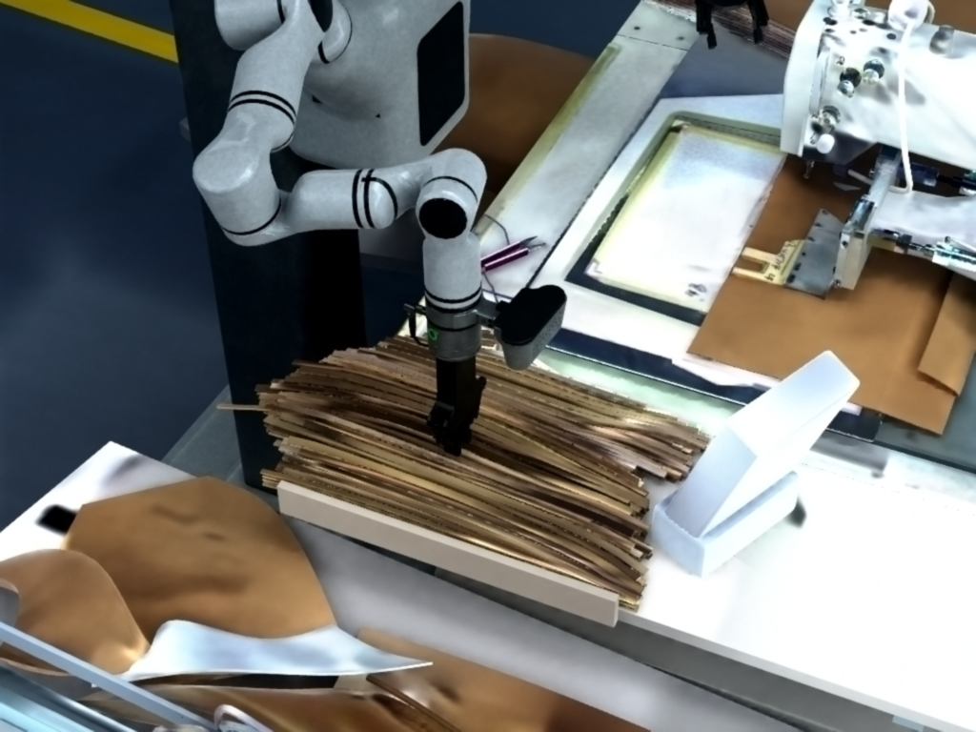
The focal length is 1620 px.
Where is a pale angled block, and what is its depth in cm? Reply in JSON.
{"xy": [781, 421], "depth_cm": 153.2}
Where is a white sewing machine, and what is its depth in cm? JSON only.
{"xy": [930, 68], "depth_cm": 188.1}
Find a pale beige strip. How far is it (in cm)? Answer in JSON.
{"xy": [557, 488], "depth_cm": 174.8}
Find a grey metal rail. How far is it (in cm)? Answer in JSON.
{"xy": [147, 700], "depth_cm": 148.4}
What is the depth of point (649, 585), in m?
1.678
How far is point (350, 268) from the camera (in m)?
2.346
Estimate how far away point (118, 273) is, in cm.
348.6
